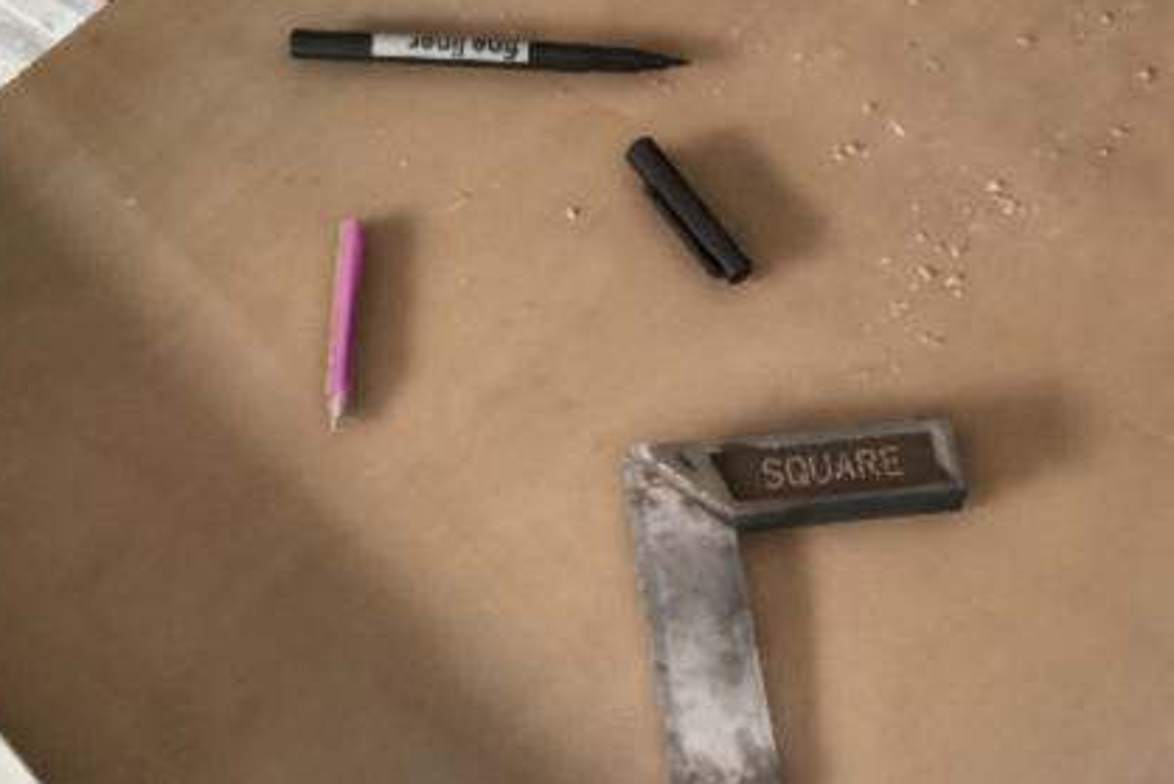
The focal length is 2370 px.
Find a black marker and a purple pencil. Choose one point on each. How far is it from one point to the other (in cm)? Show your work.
Black marker: at (414, 43), depth: about 82.6 cm
Purple pencil: at (344, 324), depth: about 76.6 cm
Gap across the image: about 10.1 cm
Depth gap = 82.6 - 76.6 = 6.0 cm
Total distance = sqrt(gap across the image^2 + depth gap^2) = sqrt(10.1^2 + 6.0^2) = 11.7 cm
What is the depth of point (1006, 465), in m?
0.749
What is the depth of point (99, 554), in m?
0.728
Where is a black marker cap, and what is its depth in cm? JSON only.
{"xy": [692, 206], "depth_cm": 78.8}
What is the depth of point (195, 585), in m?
0.723
